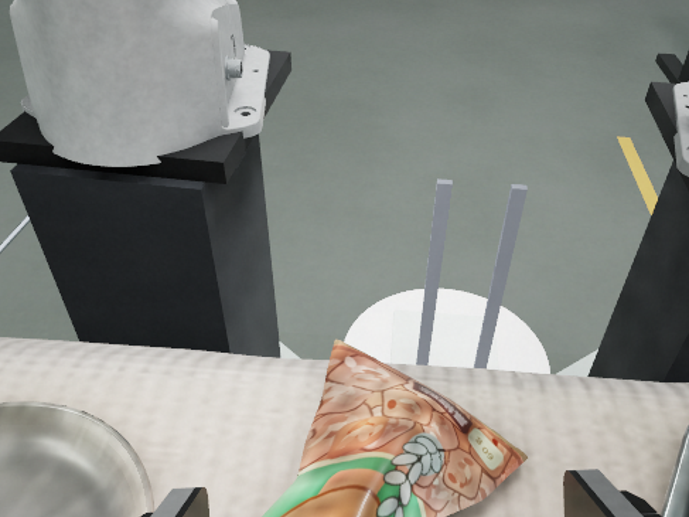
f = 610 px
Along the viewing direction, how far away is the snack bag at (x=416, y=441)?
About 0.230 m
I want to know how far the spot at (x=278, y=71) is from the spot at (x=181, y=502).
About 0.471 m
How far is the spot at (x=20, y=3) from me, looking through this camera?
About 0.411 m
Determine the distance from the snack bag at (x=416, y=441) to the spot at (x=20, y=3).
About 0.378 m
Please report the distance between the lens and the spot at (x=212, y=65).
About 0.431 m
